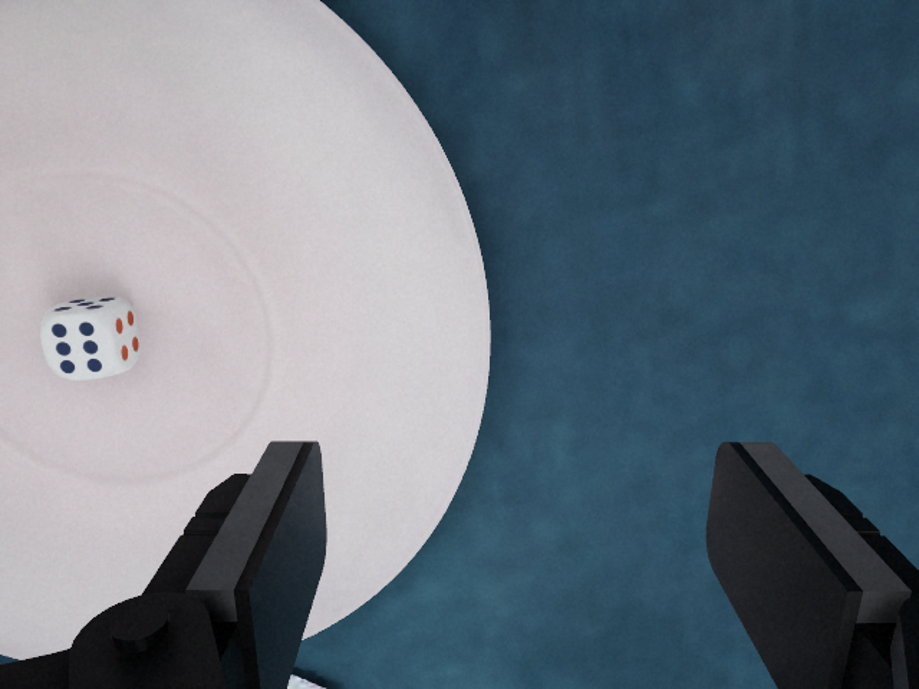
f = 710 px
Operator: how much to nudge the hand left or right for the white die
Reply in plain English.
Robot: From here, 0.103 m left.
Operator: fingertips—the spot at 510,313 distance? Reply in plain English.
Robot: roughly 0.095 m
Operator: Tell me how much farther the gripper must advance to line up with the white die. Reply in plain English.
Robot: 0.068 m from the fingertips.
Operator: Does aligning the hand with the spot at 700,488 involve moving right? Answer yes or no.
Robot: Yes
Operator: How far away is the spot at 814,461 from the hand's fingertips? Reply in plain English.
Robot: 0.148 m away.
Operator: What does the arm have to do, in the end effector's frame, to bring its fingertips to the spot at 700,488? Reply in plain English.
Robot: You'd move 0.065 m right, 0.056 m down and 0.097 m forward.
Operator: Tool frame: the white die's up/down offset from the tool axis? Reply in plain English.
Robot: Looks like 0.006 m up.
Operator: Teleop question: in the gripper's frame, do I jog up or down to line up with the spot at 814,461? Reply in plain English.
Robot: In gripper coordinates, the vertical direction toward the spot at 814,461 is down.
